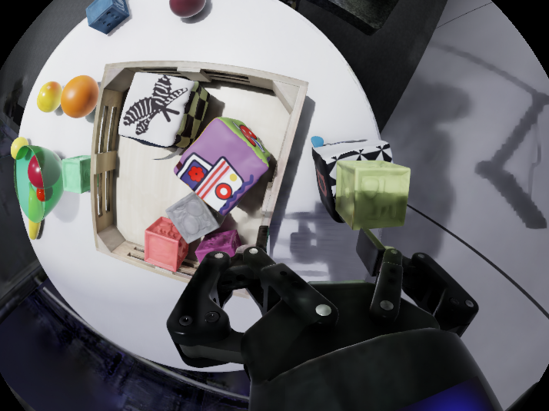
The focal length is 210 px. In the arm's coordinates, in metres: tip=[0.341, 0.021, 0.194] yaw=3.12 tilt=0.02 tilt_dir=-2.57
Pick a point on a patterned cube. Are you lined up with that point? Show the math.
Patterned cube: pixel (165, 106)
Going straight down, the gripper lands at: (296, 192)
Offset right in the picture ≈ -0.147 m
Offset up in the picture ≈ 0.113 m
Picture right, in the arm's axes = (cos(yaw), sin(yaw)) = (cos(3.12), sin(3.12)) = (-1.000, 0.022)
Picture up, in the arm's axes = (-sin(yaw), cos(yaw)) = (-0.022, -1.000)
Move = offset right * picture right + offset up * picture up = -0.147 * (-1.000, 0.022) + 0.113 * (-0.022, -1.000) = (0.145, -0.116) m
New position = tip + move = (0.341, 0.021) + (0.145, -0.116) = (0.486, -0.095) m
Length of the move = sqrt(0.145^2 + (-0.116)^2) = 0.186 m
Lined up (within 0.02 m)? 0.186 >= 0.02, so no
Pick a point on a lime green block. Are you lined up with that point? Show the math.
Lime green block: pixel (386, 184)
Going straight down, the gripper lands at: (296, 192)
Offset right in the picture ≈ 0.062 m
Offset up in the picture ≈ 0.042 m
Picture right, in the arm's axes = (cos(yaw), sin(yaw)) = (cos(3.12), sin(3.12)) = (-1.000, 0.022)
Picture up, in the arm's axes = (-sin(yaw), cos(yaw)) = (-0.022, -1.000)
Move = offset right * picture right + offset up * picture up = 0.062 * (-1.000, 0.022) + 0.042 * (-0.022, -1.000) = (-0.063, -0.041) m
New position = tip + move = (0.341, 0.021) + (-0.063, -0.041) = (0.278, -0.020) m
Length of the move = sqrt((-0.063)^2 + (-0.041)^2) = 0.075 m
Lined up (within 0.02 m)? 0.075 >= 0.02, so no
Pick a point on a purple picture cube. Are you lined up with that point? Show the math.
Purple picture cube: pixel (209, 162)
Going straight down, the gripper lands at: (296, 192)
Offset right in the picture ≈ -0.097 m
Offset up in the picture ≈ 0.050 m
Picture right, in the arm's axes = (cos(yaw), sin(yaw)) = (cos(3.12), sin(3.12)) = (-1.000, 0.022)
Picture up, in the arm's axes = (-sin(yaw), cos(yaw)) = (-0.022, -1.000)
Move = offset right * picture right + offset up * picture up = -0.097 * (-1.000, 0.022) + 0.050 * (-0.022, -1.000) = (0.096, -0.052) m
New position = tip + move = (0.341, 0.021) + (0.096, -0.052) = (0.437, -0.031) m
Length of the move = sqrt(0.096^2 + (-0.052)^2) = 0.109 m
Lined up (within 0.02 m)? 0.109 >= 0.02, so no
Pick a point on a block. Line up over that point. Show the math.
Block: pixel (169, 251)
Going straight down, the gripper lands at: (296, 192)
Offset right in the picture ≈ -0.175 m
Offset up in the picture ≈ -0.073 m
Picture right, in the arm's axes = (cos(yaw), sin(yaw)) = (cos(3.12), sin(3.12)) = (-1.000, 0.022)
Picture up, in the arm's axes = (-sin(yaw), cos(yaw)) = (-0.022, -1.000)
Move = offset right * picture right + offset up * picture up = -0.175 * (-1.000, 0.022) + (-0.073) * (-0.022, -1.000) = (0.177, 0.069) m
New position = tip + move = (0.341, 0.021) + (0.177, 0.069) = (0.518, 0.090) m
Length of the move = sqrt(0.177^2 + 0.069^2) = 0.190 m
Already lined up (within 0.02 m)? 0.190 >= 0.02, so no
